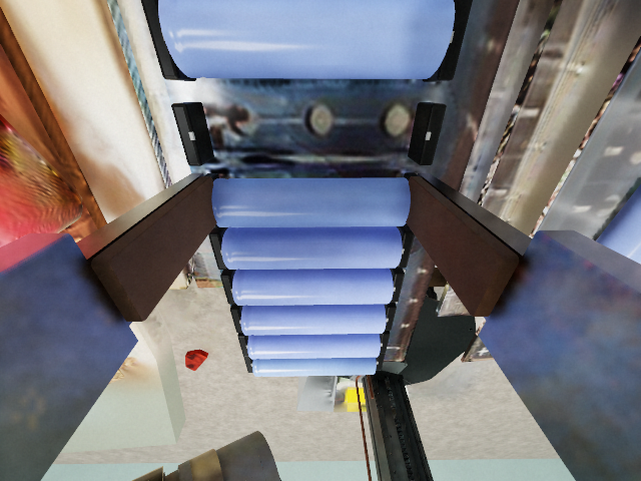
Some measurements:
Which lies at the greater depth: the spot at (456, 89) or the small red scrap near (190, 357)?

small red scrap near (190, 357)

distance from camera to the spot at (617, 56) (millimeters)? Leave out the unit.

95

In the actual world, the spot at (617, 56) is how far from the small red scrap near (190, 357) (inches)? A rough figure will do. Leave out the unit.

69

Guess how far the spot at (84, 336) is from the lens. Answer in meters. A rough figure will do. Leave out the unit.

0.04

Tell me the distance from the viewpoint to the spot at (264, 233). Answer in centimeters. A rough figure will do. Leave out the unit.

9

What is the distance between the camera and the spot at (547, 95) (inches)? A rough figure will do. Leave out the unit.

4

